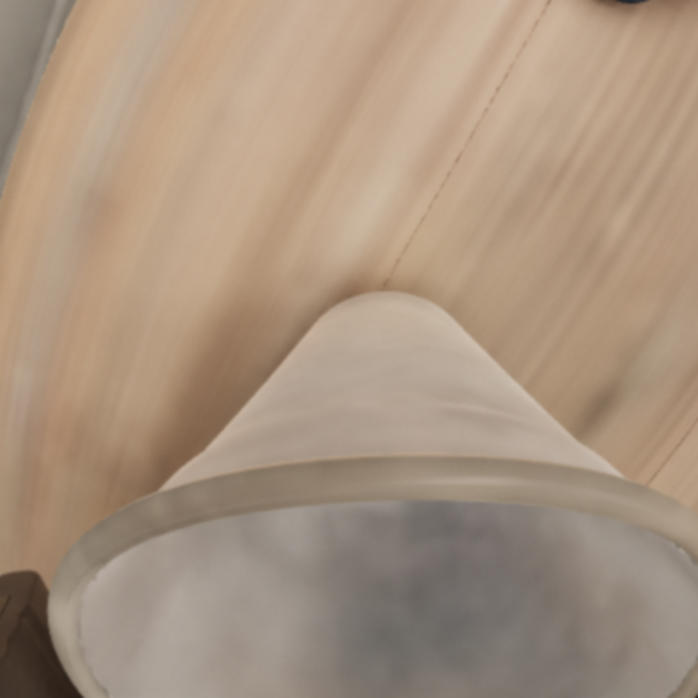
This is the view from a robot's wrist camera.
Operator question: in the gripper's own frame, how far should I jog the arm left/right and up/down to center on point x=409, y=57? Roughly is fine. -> Move 0.01 metres right and 0.11 metres up.
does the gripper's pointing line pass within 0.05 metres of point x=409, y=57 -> No.
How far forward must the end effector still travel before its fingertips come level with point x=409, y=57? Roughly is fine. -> Around 0.10 metres to go.
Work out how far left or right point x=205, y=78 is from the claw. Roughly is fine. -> Maybe 0.06 metres left.
